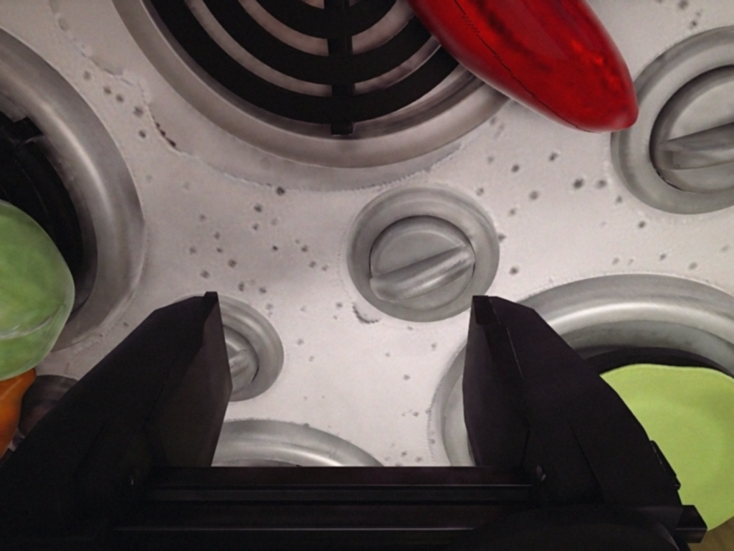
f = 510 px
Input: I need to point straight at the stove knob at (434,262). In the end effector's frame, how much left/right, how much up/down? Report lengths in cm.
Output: 2.7 cm right, 1.2 cm down.
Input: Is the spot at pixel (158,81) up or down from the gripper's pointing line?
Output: Up.
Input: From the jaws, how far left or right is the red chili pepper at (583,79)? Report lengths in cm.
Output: 5.3 cm right.
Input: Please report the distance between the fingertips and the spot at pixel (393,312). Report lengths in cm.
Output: 8.2 cm.
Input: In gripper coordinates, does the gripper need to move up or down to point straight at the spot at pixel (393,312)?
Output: Down.
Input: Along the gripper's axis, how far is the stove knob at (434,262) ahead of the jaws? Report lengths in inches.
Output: 2.3 in.
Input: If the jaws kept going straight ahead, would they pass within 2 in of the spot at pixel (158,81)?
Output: Nope.
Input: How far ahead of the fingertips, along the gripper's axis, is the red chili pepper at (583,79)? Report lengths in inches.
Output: 1.2 in.
